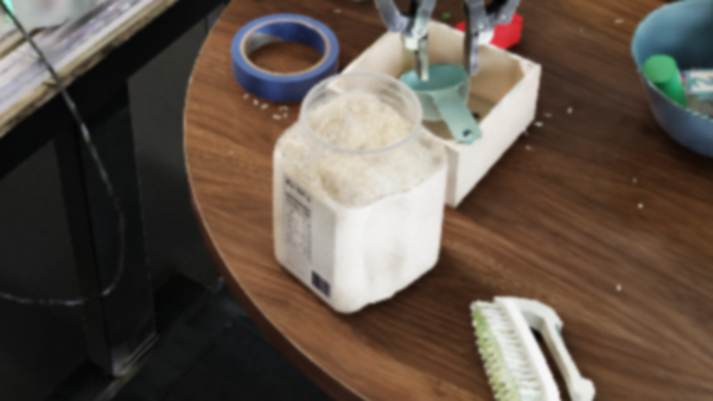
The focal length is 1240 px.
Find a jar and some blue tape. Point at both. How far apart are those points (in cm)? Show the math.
Jar: at (356, 204), depth ≈ 84.9 cm
Blue tape: at (282, 86), depth ≈ 109.8 cm
Difference in the image plane ≈ 8.6 cm
Depth difference = 109.8 - 84.9 = 24.9 cm
Total distance = √(difference in the image plane² + depth difference²) = √(8.6² + 24.9²) = 26.3 cm
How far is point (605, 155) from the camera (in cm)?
105.2
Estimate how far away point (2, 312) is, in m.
2.219
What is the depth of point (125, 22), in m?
1.591
